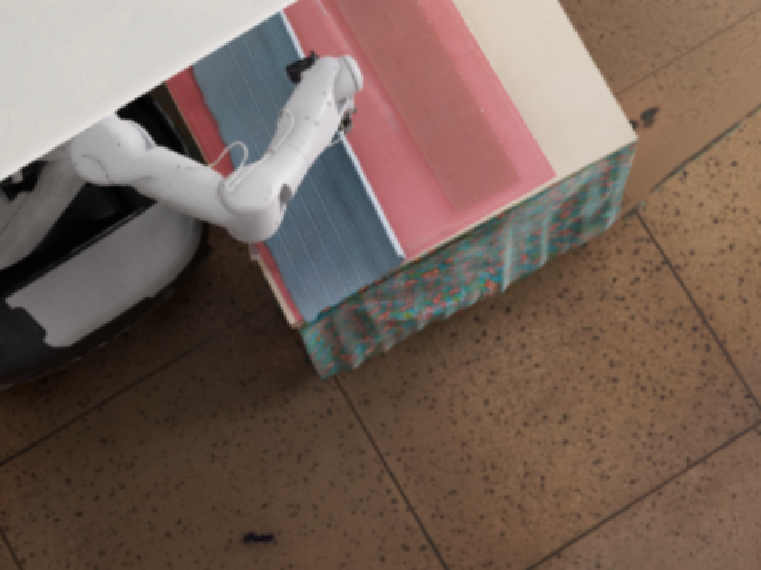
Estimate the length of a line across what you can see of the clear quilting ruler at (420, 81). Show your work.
Real span ≈ 15.1 cm
Endpoints: (390, 99), (453, 62)
Apparent span = √((453 - 390)² + (99 - 62)²) = 73 px
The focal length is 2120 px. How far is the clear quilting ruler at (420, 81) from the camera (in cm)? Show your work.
Depth = focal length · real span / apparent span = 2120 · 15.1 / 73 = 438.5 cm
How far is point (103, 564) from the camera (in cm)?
481.9
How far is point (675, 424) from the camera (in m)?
4.930
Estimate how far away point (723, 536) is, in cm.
485.6
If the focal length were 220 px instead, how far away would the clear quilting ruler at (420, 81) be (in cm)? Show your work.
Depth = focal length · real span / apparent span = 220 · 15.1 / 73 = 45.5 cm
